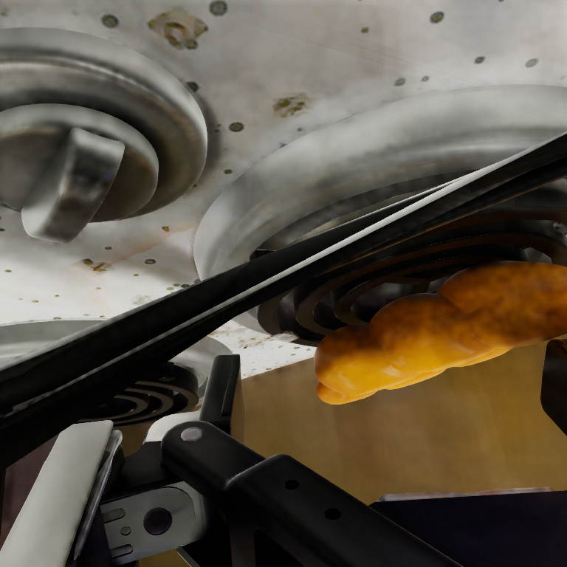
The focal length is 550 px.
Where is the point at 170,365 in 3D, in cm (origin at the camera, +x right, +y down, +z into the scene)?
(-4.6, 3.3, 22.6)

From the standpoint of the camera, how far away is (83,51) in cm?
8.9

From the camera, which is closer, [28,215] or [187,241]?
[28,215]

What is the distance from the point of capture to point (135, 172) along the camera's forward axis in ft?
0.350

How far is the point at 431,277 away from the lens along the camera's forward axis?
0.548ft

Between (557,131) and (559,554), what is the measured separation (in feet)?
0.257

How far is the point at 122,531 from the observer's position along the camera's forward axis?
104 millimetres

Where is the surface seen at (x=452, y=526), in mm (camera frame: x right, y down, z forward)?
(26, 38, 86)

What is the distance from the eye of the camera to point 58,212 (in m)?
0.099

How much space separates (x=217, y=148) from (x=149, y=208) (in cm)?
2.3

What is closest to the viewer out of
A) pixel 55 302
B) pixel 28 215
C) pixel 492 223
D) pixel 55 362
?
pixel 55 362

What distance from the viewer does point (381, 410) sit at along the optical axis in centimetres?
24.9

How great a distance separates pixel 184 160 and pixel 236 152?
1.3 cm

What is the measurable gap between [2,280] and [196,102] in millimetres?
95

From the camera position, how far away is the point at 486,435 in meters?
0.219

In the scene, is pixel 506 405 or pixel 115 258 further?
pixel 506 405

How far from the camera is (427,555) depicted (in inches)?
2.84
